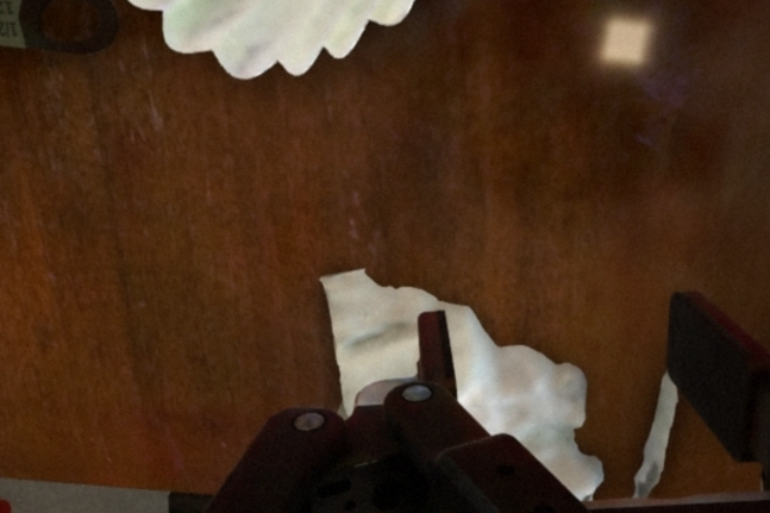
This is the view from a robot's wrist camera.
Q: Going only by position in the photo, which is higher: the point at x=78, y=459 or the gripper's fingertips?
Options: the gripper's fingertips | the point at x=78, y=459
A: the gripper's fingertips
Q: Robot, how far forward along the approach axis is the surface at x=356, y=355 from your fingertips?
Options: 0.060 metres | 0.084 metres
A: 0.084 metres
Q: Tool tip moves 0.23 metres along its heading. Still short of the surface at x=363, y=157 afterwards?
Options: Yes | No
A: No
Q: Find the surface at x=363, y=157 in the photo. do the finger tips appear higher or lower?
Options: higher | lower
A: lower
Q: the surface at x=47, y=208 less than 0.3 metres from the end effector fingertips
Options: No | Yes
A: Yes
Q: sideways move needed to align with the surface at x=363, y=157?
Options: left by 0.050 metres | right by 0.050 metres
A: left by 0.050 metres
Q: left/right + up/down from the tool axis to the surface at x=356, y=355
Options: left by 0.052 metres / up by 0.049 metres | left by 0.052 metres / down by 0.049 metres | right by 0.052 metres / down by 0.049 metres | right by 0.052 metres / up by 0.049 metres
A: left by 0.052 metres / down by 0.049 metres
